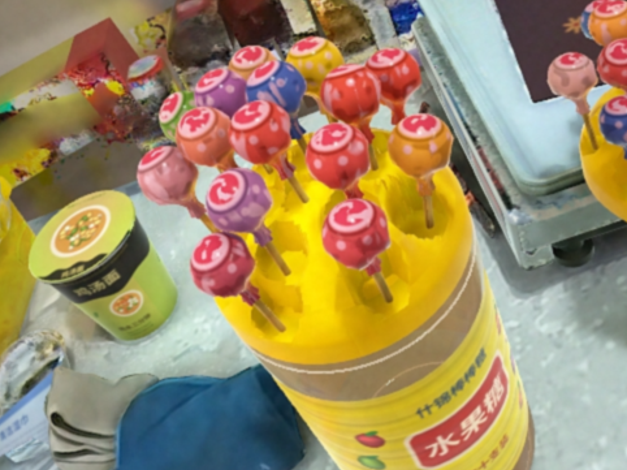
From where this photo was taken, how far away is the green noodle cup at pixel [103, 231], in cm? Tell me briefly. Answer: 62.8 cm from the camera.
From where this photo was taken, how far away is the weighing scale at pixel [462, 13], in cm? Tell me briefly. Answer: 65.9 cm from the camera.
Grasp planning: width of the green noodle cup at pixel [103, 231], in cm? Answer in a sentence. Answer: I'd say 9.3 cm.
